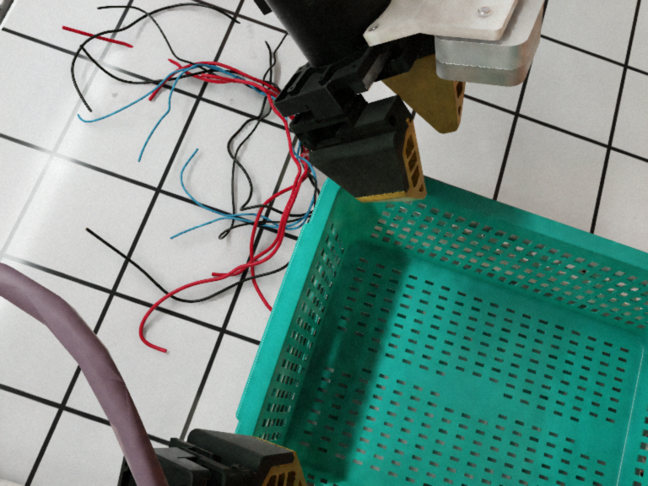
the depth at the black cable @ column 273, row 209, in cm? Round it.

Roughly 49 cm

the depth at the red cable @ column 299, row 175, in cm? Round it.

Roughly 49 cm

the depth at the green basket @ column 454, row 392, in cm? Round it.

Roughly 49 cm

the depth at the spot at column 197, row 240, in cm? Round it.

Roughly 51 cm

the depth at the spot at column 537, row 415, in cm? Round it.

Roughly 49 cm

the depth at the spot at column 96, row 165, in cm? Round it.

Roughly 52 cm

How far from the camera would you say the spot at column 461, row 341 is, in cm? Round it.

Roughly 50 cm

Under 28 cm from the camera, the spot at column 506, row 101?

No

